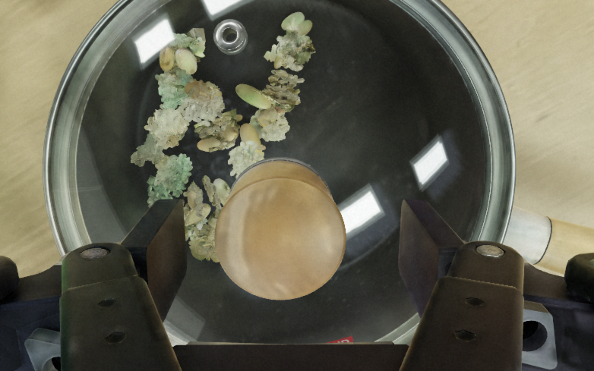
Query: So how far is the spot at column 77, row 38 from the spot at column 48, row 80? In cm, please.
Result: 2.7 cm
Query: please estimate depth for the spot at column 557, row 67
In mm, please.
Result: 260 mm
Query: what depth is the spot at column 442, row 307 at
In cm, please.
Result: 6.5 cm
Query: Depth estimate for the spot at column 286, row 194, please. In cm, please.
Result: 13.3 cm
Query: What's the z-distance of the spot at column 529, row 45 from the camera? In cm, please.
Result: 25.7 cm
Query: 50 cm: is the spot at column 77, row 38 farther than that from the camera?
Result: no
